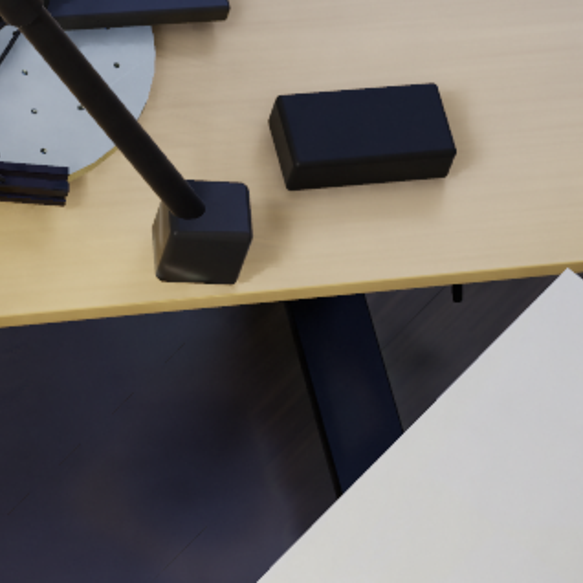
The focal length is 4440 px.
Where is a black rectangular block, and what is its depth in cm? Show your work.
Pixel: (338, 142)
Edges: (273, 144), (450, 128)
Span in the image = √((450 - 273)² + (144 - 128)²) = 178 px
Actual span ≈ 15.1 cm
Distance from the camera = focal length × actual span / span in the image = 4440 × 15.1 / 178 = 376.7 cm
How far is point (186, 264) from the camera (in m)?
3.638
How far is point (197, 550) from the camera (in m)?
4.481
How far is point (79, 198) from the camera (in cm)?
369.1
